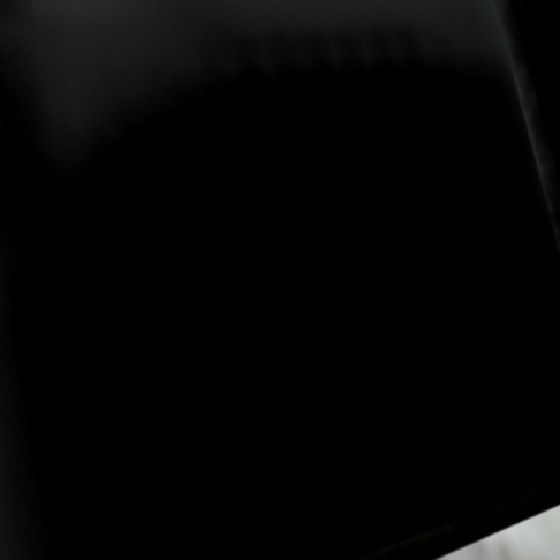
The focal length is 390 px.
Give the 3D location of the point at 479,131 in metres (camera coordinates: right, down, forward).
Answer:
(1.021, -0.754, 2.017)

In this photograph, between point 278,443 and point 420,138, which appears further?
point 420,138

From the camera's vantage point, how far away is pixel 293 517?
5.228ft

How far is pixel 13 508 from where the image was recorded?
1408mm

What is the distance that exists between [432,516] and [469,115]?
1929 mm

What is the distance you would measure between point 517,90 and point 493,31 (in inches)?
13.48

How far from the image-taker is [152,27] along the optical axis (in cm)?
174.2

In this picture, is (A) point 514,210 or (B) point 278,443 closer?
(B) point 278,443

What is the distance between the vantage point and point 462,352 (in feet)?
6.04

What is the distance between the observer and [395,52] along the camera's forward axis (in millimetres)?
1976

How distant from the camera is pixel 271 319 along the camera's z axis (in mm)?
1680

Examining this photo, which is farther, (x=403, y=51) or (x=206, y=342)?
(x=403, y=51)

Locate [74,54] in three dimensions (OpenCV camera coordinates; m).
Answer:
(-0.848, -0.927, 1.659)

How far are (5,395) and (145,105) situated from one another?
126.4 centimetres

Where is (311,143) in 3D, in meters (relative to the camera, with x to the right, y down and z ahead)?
(0.145, -0.625, 1.822)

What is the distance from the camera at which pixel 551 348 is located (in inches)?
76.42

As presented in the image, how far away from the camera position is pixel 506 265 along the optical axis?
76.74 inches

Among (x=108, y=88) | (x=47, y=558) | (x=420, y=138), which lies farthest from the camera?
(x=420, y=138)

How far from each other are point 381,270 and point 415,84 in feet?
3.16

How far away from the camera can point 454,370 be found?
1821 mm

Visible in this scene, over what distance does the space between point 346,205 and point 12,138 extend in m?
1.39

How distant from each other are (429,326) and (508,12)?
170.0 cm

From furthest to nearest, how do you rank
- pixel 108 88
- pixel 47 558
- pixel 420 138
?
pixel 420 138 → pixel 108 88 → pixel 47 558
